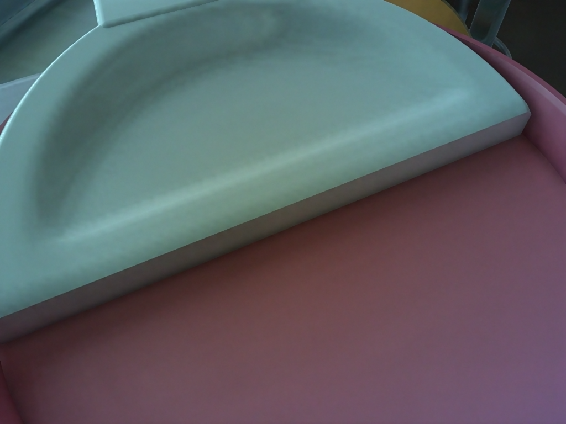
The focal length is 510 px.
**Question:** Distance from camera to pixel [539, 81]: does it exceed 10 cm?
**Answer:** No.

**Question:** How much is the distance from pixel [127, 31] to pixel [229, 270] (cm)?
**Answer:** 3.5 cm.

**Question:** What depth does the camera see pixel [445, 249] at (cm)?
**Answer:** 6.4 cm.

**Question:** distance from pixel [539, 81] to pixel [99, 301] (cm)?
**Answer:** 6.6 cm.

